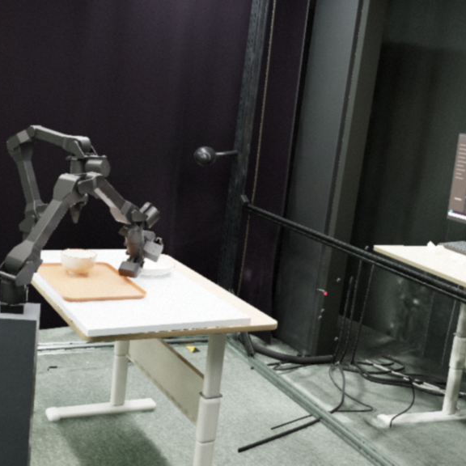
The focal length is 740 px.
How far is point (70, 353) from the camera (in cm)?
338.3
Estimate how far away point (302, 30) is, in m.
3.55
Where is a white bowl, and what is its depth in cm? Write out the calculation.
Pixel: (78, 262)
Edges: (60, 261), (96, 261)
Apparent size = 96 − 60 = 36 px
Real size ≈ 11.1 cm
Depth = focal length × real size / apparent size = 740 × 11.1 / 36 = 228.2 cm
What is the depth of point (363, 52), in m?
3.29
